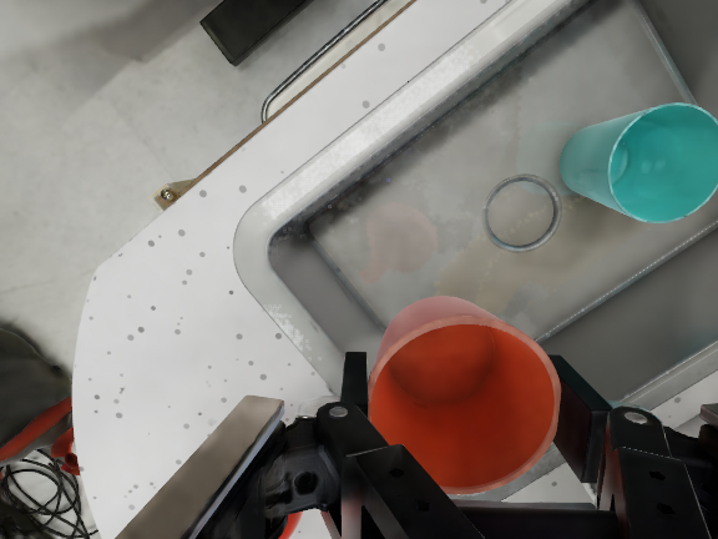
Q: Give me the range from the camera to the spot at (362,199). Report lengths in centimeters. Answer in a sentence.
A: The z-distance from the camera to the spot at (362,199) is 26.8 cm.
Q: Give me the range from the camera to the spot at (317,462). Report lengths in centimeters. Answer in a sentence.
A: The z-distance from the camera to the spot at (317,462) is 11.2 cm.
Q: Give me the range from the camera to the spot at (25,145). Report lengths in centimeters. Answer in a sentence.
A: The z-distance from the camera to the spot at (25,145) is 73.5 cm.
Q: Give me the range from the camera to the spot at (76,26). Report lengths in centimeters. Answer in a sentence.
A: The z-distance from the camera to the spot at (76,26) is 69.4 cm.
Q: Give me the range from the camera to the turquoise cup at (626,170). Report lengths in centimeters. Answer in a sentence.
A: The z-distance from the camera to the turquoise cup at (626,170) is 26.0 cm.
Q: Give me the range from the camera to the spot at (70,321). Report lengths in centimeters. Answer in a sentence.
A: The z-distance from the camera to the spot at (70,321) is 80.8 cm.
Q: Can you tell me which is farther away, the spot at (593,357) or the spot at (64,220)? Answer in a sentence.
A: As for the spot at (593,357) and the spot at (64,220), the farther away is the spot at (64,220).
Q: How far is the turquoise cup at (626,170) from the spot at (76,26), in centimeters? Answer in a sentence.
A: The estimated distance from the spot at (76,26) to the turquoise cup at (626,170) is 76.9 cm.
